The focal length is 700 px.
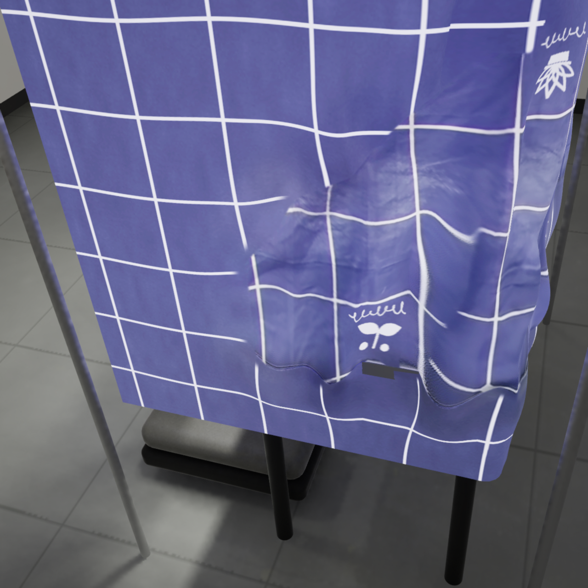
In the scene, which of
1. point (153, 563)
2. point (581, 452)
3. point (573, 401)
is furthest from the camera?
point (573, 401)

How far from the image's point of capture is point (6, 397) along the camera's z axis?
233.5 centimetres

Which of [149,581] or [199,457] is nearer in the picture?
[149,581]

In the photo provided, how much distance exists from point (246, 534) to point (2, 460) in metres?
0.809

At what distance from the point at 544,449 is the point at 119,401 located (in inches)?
51.85

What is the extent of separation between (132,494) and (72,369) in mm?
612

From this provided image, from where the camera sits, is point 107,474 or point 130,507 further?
point 107,474

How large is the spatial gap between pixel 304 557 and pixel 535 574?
25.50 inches

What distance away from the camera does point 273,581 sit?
175.0 cm

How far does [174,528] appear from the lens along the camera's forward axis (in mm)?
1892

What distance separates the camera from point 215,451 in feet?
6.092

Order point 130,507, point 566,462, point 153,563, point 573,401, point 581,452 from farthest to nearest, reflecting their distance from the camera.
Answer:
point 573,401 → point 581,452 → point 153,563 → point 130,507 → point 566,462

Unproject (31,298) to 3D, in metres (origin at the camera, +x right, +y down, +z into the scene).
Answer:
(-1.035, 0.017, 2.766)

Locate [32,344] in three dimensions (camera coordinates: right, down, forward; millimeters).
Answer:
(-947, 182, 2542)

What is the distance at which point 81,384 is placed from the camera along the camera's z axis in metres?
1.443

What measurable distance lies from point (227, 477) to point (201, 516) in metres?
0.136

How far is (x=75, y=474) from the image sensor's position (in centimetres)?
205.9

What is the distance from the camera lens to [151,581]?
1.773 metres

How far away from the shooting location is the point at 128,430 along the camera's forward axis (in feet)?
7.158

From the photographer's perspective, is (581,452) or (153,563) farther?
(581,452)

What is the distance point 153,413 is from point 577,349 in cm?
139.0

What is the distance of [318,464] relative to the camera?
1941mm

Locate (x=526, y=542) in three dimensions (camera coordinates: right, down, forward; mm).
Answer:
(592, 633, 1787)
